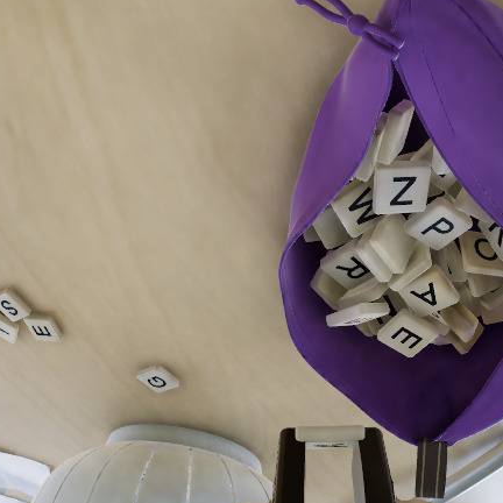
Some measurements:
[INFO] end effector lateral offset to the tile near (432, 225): Right by 1.5 inches
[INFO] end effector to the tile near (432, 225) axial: 2.1 inches
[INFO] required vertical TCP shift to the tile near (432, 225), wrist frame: Up by 2.1 inches
